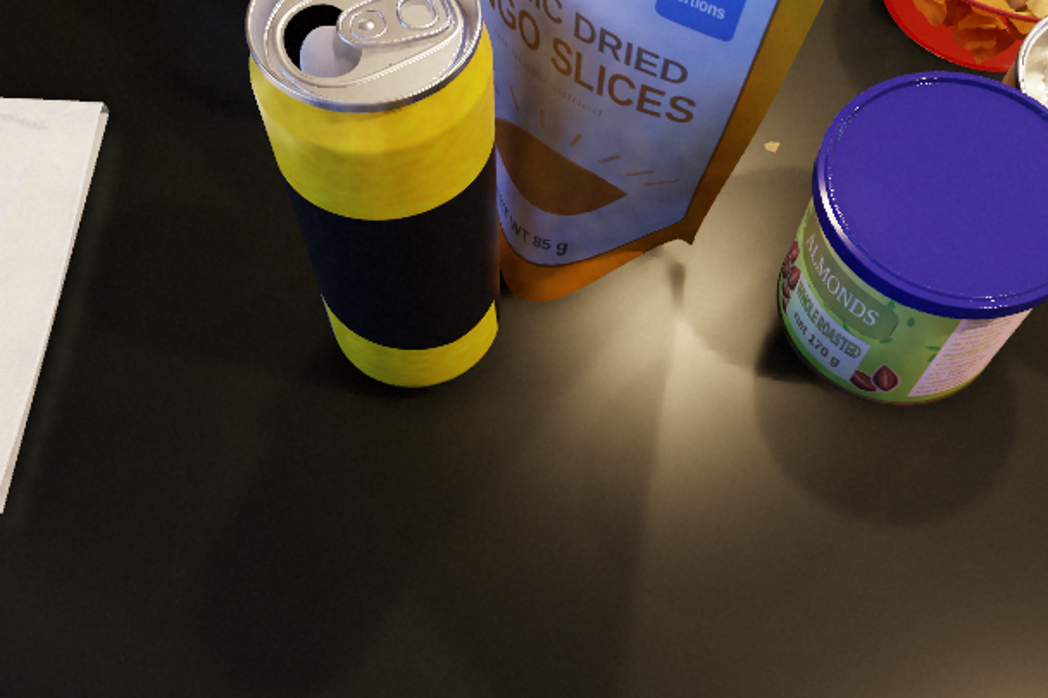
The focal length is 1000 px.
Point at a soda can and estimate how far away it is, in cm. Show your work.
Pixel: (400, 271)
Endpoints: (286, 186), (494, 134)
Apparent span = √((494 - 286)² + (186 - 134)²) = 214 px
Actual span ≈ 5.4 cm
Distance = focal length × actual span / apparent span = 1000 × 5.4 / 214 = 25.2 cm
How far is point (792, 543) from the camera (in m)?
0.32
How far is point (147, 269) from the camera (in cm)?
36.3
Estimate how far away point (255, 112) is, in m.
0.40
